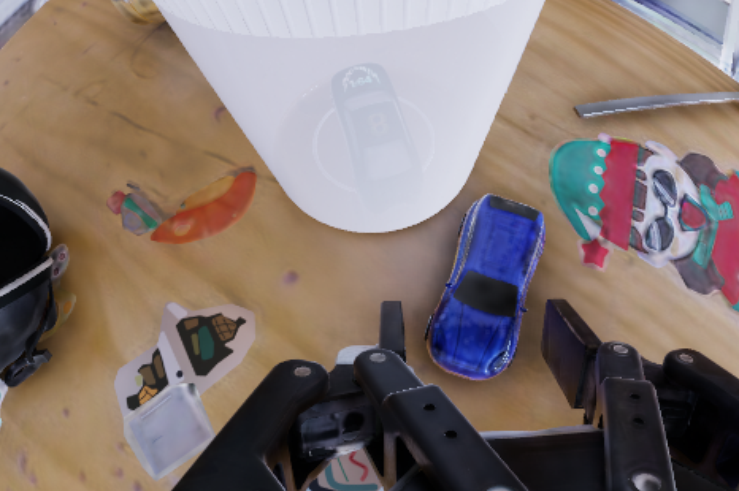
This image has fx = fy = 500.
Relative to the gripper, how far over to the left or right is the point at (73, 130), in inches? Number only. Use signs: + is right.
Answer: -7.7
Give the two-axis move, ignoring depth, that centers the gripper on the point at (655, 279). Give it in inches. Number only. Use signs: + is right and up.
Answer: (3.3, 0.4)
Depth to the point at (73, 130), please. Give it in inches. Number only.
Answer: 8.4
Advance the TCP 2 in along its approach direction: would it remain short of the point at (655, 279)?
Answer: No
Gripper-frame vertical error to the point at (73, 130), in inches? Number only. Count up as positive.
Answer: 3.0
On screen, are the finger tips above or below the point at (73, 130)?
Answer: Below
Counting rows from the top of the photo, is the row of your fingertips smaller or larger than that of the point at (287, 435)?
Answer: Smaller
